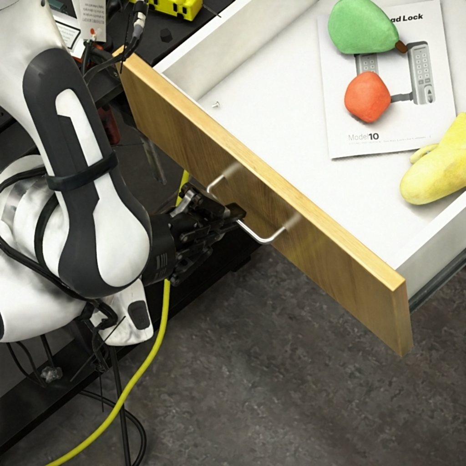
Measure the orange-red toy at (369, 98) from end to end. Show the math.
Real size: about 5.2 cm
Endpoints: (350, 81), (384, 111)
Size in the image = sqrt((384 - 350)^2 + (111 - 81)^2) = 45 px
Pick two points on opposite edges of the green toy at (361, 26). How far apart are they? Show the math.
Real size: about 8.0 cm
Endpoints: (327, 27), (395, 26)
Size in the image = sqrt((395 - 327)^2 + (27 - 26)^2) = 68 px
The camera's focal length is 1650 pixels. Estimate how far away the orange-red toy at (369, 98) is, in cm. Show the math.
Depth = focal length * real size / size in the image = 1650 * 5.2 / 45 = 190.7 cm
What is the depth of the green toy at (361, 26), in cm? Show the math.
Depth = focal length * real size / size in the image = 1650 * 8.0 / 68 = 194.1 cm
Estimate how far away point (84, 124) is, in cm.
147.9
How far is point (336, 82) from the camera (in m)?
1.968
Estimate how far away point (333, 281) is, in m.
1.811
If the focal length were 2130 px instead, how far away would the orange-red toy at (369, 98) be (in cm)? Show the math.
Depth = focal length * real size / size in the image = 2130 * 5.2 / 45 = 246.1 cm
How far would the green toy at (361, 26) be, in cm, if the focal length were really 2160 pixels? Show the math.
Depth = focal length * real size / size in the image = 2160 * 8.0 / 68 = 254.1 cm
